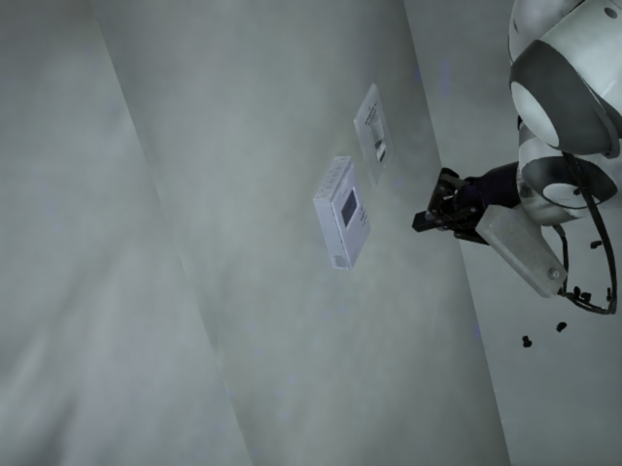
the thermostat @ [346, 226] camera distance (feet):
8
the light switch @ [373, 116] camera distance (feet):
8
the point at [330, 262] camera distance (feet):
8
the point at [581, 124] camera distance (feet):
5
